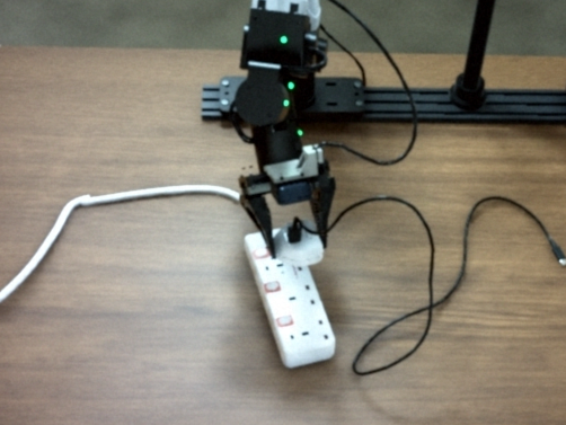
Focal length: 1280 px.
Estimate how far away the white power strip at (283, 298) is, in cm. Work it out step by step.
True size ≈ 6.6 cm
Endpoints: (264, 305), (315, 287)
Size in the image = √((315 − 264)² + (305 − 287)²) = 54 px
Depth = focal length × true size ÷ size in the image = 1280 × 6.6 ÷ 54 = 156.4 cm
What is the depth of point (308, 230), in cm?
145.9
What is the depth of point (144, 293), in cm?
156.2
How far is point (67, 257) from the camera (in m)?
1.590
